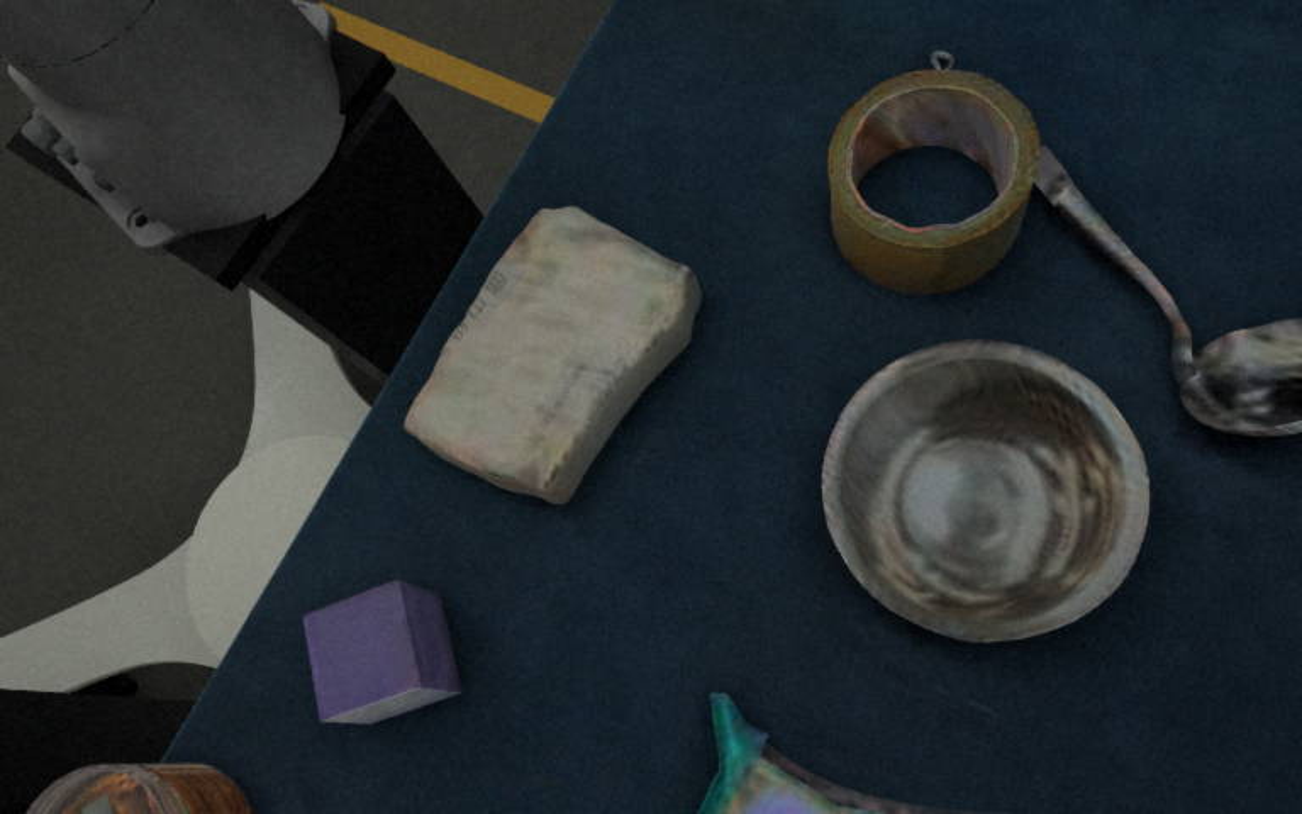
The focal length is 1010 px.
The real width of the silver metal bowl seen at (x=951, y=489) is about 5.3 inches.
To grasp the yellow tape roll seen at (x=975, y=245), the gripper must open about 3.6 inches.
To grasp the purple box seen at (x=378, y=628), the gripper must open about 2.6 inches.
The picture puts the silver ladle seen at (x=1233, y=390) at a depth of 18.4 inches.
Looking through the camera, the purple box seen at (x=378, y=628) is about 18.3 inches away.
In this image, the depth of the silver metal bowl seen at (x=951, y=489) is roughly 18.9 inches.
